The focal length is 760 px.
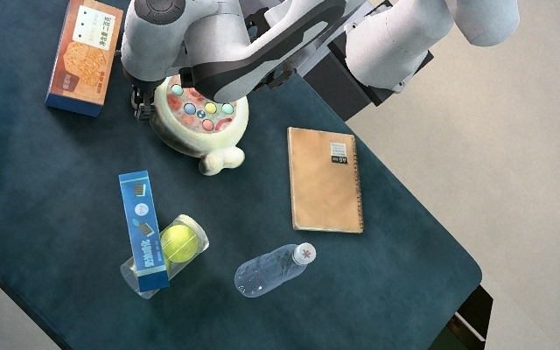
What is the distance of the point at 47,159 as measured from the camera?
1292mm

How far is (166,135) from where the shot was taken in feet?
4.47

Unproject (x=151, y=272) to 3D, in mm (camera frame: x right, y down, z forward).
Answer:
(-197, 150, 1171)

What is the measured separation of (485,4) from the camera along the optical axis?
50.41 inches

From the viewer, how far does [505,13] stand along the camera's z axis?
1297 millimetres

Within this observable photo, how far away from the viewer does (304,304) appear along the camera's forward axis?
4.636ft

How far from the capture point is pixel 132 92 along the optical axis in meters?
1.40

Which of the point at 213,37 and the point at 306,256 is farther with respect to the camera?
the point at 306,256

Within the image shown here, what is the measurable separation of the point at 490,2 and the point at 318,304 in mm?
622

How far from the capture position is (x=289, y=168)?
1.49m

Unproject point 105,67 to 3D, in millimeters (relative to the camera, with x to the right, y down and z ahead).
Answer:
(-305, -187, 1329)

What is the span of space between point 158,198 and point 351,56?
0.53 m

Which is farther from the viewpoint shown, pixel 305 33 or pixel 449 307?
pixel 449 307

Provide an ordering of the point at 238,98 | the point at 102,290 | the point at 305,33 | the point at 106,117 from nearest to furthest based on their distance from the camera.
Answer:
the point at 305,33 → the point at 238,98 → the point at 102,290 → the point at 106,117

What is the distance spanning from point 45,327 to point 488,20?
902mm

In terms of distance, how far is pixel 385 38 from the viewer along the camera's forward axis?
4.962ft

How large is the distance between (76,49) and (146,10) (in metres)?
0.31

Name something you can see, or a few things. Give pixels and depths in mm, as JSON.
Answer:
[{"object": "clear water bottle", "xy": [276, 262], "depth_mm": 1214}, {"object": "cookie box", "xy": [155, 280], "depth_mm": 1184}, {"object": "brown spiral notebook", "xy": [314, 162], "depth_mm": 1510}]
